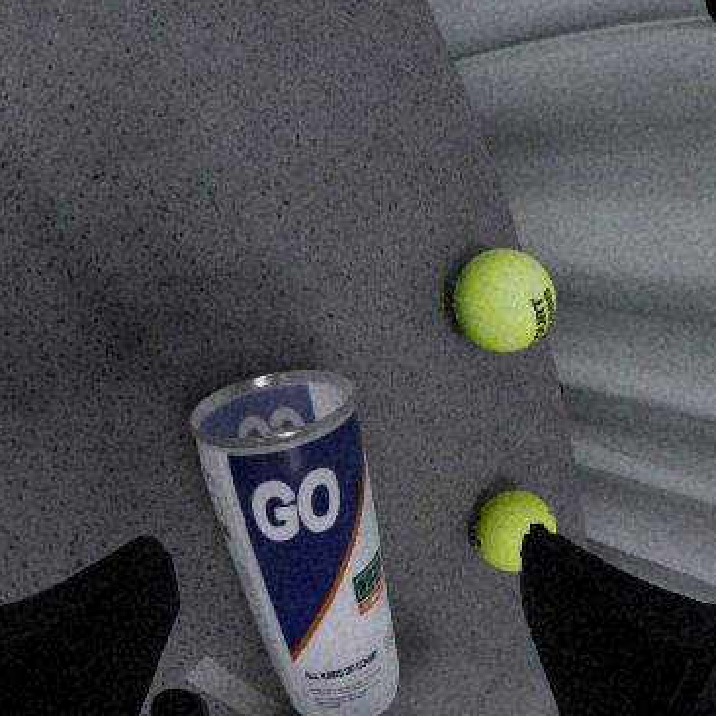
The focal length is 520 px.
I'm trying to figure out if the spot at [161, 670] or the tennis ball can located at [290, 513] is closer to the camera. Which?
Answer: The tennis ball can located at [290, 513].
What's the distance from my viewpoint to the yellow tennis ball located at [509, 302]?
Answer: About 293 millimetres.
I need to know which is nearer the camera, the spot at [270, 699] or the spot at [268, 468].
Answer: The spot at [268, 468].
